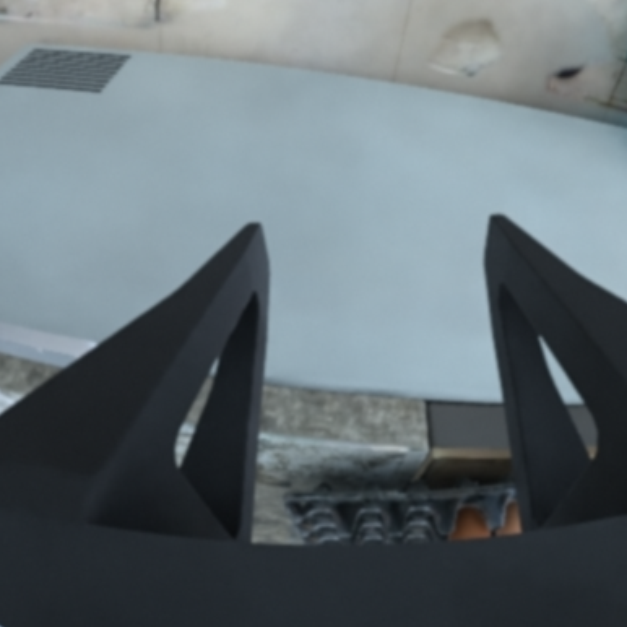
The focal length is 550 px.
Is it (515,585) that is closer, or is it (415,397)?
(515,585)

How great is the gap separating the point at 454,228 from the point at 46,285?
19.94 inches

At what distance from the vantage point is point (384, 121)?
863 mm

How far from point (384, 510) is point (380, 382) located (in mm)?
127

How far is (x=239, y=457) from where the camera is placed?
0.331ft

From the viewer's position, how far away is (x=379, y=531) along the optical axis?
0.540 metres

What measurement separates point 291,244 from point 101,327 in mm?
241

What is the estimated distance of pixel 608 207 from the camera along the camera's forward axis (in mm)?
779

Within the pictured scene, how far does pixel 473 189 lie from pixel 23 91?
77.0 centimetres

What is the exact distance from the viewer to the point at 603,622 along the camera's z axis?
35 millimetres

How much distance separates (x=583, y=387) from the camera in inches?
2.59

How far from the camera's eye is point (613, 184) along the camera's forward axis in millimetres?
828

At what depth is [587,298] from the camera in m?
0.072

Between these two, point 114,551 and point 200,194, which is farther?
point 200,194

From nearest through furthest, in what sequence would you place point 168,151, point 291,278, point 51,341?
1. point 51,341
2. point 291,278
3. point 168,151

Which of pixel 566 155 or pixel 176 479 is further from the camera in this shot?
pixel 566 155

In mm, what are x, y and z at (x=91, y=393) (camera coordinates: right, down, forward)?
(-26, 10, 61)

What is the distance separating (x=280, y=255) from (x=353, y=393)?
19.2 centimetres

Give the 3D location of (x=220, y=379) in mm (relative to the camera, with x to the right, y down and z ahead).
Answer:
(-18, 13, 106)

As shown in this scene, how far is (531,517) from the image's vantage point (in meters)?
0.091

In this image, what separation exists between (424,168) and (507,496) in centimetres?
50.4

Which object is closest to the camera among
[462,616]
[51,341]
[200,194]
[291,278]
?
[462,616]

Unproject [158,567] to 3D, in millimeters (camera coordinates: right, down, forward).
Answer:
(-14, 23, 44)
